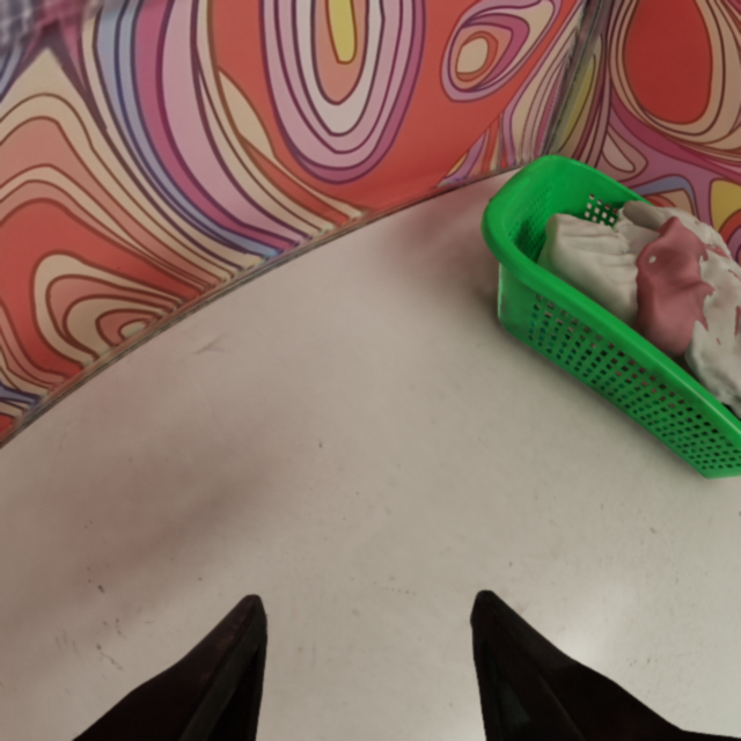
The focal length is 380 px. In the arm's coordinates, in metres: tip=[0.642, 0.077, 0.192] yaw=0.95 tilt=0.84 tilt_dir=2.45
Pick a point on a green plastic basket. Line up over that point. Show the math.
Green plastic basket: at (532, 189)
Spot straight below the gripper: (352, 594)
Offset right in the picture ≈ 0.165 m
Offset up in the picture ≈ 0.307 m
Picture right, in the arm's axes = (cos(yaw), sin(yaw)) = (cos(0.95), sin(0.95)) = (0.582, 0.813)
Picture up, in the arm's axes = (-sin(yaw), cos(yaw)) = (-0.813, 0.582)
Move = offset right * picture right + offset up * picture up = 0.165 * (0.582, 0.813) + 0.307 * (-0.813, 0.582) = (-0.154, 0.313) m
Target = tip + move = (0.642, 0.077) + (-0.154, 0.313) = (0.488, 0.390) m
Distance to move = sqrt((-0.154)^2 + 0.313^2) = 0.349 m
Lined up before moving (within 0.02 m)? 0.349 >= 0.02, so no
